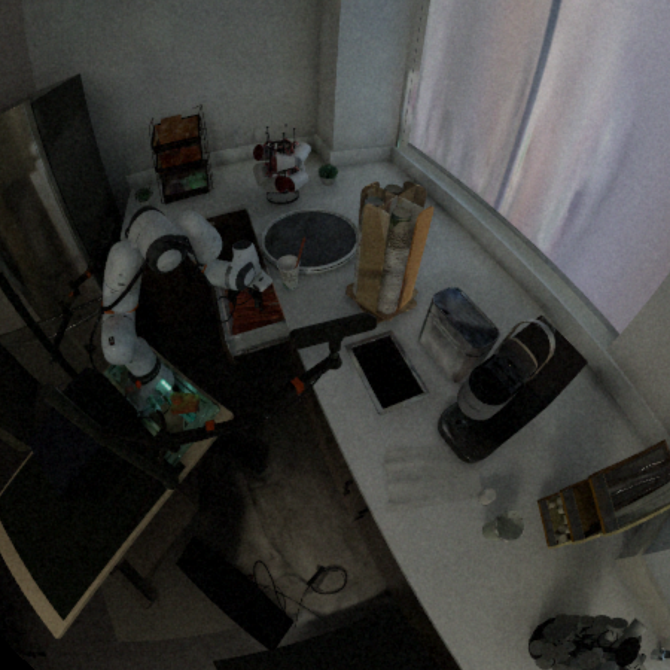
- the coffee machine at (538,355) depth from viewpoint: 78.1 centimeters
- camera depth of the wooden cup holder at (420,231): 97.6 centimeters
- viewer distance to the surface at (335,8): 124.6 centimeters
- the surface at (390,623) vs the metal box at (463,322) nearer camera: the metal box at (463,322)
